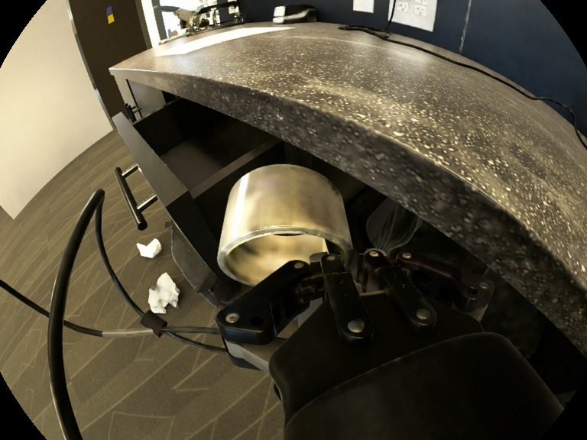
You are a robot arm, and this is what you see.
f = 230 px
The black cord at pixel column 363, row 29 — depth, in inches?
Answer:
13.7
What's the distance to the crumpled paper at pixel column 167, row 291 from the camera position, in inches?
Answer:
33.7
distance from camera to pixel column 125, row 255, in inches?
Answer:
40.9
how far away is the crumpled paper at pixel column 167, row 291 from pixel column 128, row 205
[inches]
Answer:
31.6
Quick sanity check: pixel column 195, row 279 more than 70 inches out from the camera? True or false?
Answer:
False.
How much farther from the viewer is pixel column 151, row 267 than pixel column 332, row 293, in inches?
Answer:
35.8
